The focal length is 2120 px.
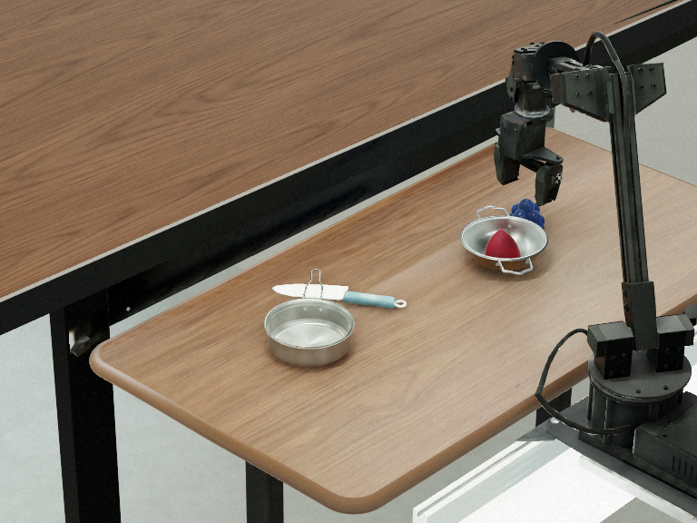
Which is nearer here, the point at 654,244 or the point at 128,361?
the point at 128,361

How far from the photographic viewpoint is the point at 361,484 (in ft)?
6.743

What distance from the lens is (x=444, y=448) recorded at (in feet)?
6.909

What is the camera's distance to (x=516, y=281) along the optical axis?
237.4cm

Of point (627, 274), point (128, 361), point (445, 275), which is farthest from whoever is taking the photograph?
point (445, 275)

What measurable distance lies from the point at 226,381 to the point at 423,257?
32.9 centimetres

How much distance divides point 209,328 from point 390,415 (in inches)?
9.84

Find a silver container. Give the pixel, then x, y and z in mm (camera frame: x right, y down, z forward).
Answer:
[487,226], at (160, -40, 2437)

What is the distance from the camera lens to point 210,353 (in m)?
2.246

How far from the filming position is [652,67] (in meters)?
2.079

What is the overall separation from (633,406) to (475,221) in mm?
415

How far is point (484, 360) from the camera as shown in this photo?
2.241 metres

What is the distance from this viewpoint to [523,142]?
2.375m

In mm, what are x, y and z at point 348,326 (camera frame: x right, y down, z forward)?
(0, 69, 2263)

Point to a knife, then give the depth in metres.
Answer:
(329, 293), 2.340 metres

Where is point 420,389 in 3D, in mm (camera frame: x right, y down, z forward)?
(75, 132, 2194)

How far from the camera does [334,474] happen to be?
2069 millimetres

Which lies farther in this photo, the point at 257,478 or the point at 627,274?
the point at 257,478
